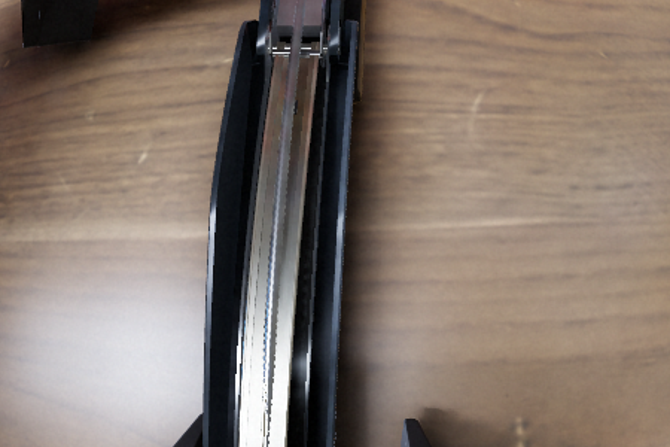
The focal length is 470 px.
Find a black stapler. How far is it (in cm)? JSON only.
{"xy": [250, 279], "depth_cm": 10.4}
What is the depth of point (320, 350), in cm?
12.0
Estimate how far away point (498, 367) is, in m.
0.13
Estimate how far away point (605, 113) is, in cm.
14.8
